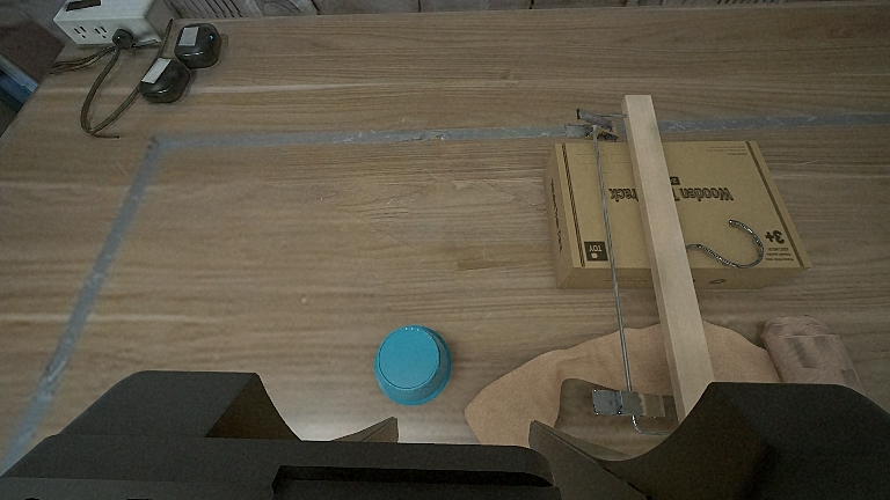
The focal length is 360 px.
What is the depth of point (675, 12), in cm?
57.1
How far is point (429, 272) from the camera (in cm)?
39.5
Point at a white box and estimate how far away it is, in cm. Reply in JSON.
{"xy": [104, 15], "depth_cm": 54.2}
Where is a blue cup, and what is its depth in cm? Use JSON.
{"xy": [414, 379], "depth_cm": 30.9}
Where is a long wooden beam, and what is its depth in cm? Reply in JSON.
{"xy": [684, 331], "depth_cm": 28.8}
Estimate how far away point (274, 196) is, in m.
0.444
